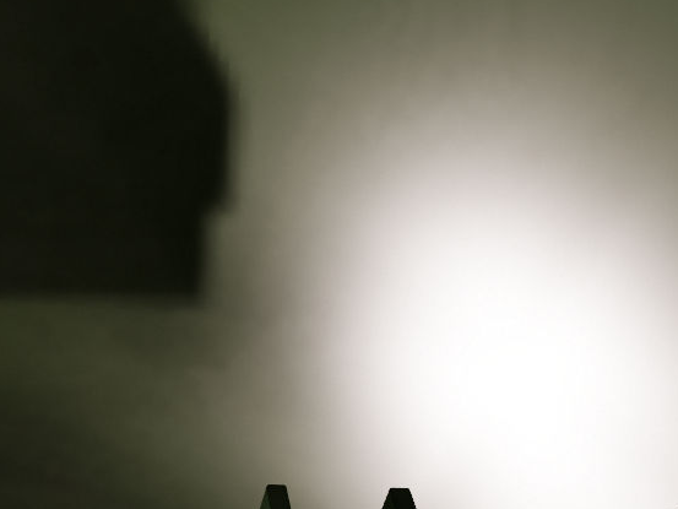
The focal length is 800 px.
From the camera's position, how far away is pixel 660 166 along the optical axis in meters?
0.132

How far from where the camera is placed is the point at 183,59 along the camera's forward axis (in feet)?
0.356

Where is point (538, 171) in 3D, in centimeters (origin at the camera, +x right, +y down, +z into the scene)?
(2.9, -1.3, 12.9)

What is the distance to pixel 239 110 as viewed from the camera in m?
0.114

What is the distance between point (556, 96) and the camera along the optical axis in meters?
0.122

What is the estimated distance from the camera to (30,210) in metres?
0.117

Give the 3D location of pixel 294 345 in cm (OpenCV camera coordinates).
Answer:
(-0.8, 1.6, 14.0)

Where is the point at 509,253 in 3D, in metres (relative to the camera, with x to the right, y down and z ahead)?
(0.026, 0.000, 0.136)

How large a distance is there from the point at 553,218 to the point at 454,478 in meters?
0.060

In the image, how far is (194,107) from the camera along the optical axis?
113 mm

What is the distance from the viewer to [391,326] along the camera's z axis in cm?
14.1

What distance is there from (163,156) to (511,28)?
5.1 centimetres

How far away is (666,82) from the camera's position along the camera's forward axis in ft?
0.408

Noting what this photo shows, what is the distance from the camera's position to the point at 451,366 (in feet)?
0.487
